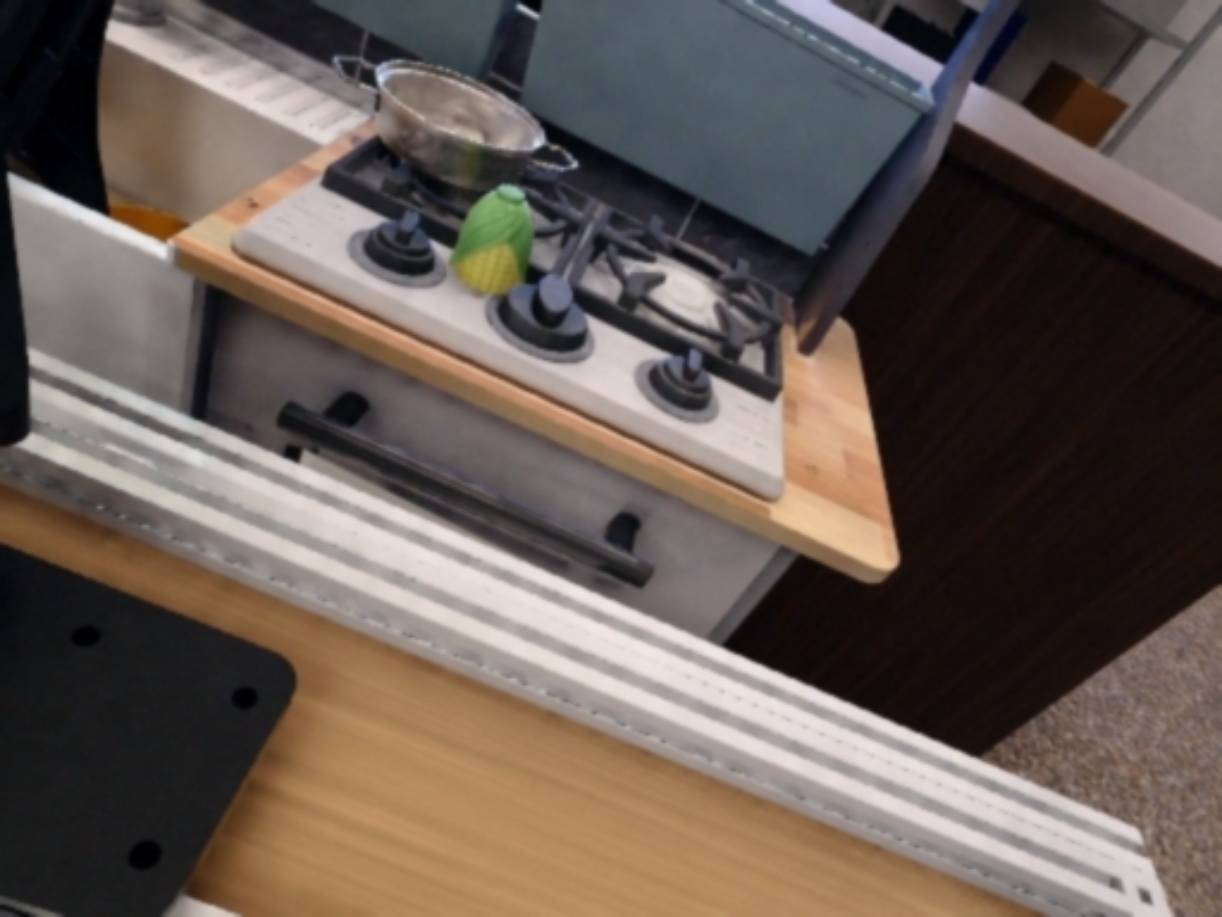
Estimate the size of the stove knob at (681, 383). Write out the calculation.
True size ≈ 3.1 cm
Edges: (671, 356), (691, 410)
Size in pixels = √((691 - 671)² + (410 - 356)²) = 58 px
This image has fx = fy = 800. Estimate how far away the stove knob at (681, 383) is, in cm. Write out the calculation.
Depth = focal length × true size / size in pixels = 800 × 3.1 / 58 = 42.8 cm
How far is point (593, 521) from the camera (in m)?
0.433
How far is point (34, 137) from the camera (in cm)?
38.2
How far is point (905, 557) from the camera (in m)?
0.928
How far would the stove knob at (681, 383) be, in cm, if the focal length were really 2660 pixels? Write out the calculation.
Depth = focal length × true size / size in pixels = 2660 × 3.1 / 58 = 142.2 cm
